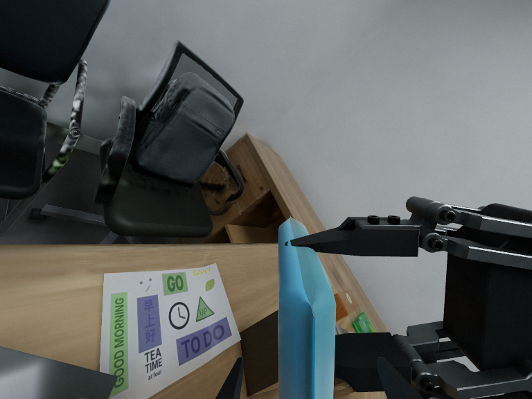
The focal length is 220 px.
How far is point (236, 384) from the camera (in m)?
0.069
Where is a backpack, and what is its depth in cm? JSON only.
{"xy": [182, 135], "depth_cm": 90.2}
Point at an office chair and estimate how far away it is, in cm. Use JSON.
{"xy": [173, 204], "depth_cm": 94.4}
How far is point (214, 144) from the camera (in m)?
1.029
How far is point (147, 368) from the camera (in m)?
0.267
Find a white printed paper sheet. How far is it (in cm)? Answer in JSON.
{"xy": [167, 328], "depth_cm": 31.2}
